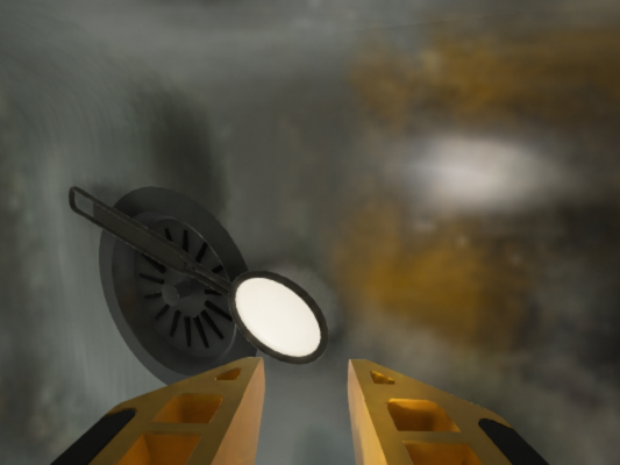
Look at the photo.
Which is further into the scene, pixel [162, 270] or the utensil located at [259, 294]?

pixel [162, 270]

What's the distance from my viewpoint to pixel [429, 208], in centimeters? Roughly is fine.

10

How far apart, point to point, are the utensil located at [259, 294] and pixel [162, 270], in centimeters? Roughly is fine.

8

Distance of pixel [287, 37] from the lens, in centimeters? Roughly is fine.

9

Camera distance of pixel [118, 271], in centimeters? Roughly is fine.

18

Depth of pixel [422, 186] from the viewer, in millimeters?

96

